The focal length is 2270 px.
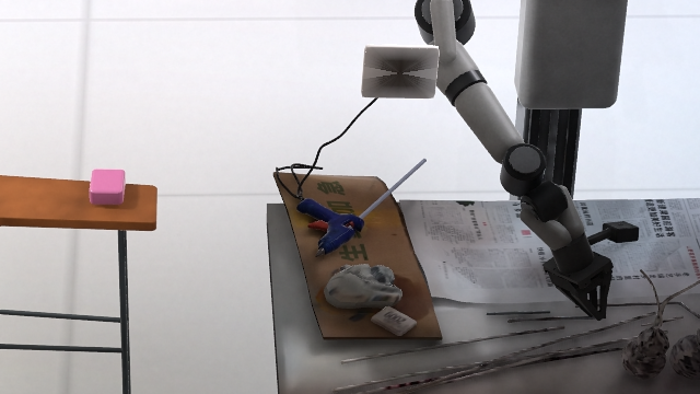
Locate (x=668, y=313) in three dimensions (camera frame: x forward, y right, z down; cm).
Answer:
(350.0, 49.2, 18.0)

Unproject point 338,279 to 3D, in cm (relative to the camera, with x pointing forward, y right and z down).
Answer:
(347.2, -1.8, 12.6)

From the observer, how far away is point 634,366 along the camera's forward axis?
3.333m

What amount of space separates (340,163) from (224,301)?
1.945ft

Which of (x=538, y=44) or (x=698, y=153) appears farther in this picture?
(x=698, y=153)

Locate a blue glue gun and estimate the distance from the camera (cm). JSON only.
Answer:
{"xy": [330, 220], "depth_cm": 359.9}

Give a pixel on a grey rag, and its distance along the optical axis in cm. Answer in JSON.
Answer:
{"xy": [340, 286], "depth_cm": 345.9}

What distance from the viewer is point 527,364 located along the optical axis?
3.378 metres

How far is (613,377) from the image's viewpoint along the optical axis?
11.036 ft

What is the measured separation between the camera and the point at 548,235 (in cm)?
335.6

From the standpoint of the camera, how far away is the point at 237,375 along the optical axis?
14.857 feet

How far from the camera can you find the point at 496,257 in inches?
142.02

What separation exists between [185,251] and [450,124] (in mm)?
805

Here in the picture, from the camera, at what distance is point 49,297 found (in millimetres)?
4728

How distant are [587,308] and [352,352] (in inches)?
14.15

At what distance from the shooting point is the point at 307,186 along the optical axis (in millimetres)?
3711

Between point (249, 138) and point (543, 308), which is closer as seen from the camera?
point (543, 308)

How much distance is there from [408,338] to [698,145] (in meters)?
2.060

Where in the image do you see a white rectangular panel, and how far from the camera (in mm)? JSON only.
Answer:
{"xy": [412, 73], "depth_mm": 3271}

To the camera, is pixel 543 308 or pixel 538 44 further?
pixel 538 44

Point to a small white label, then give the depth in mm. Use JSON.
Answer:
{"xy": [397, 325], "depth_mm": 3414}

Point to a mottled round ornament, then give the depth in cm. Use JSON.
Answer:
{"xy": [645, 348], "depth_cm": 330.6}
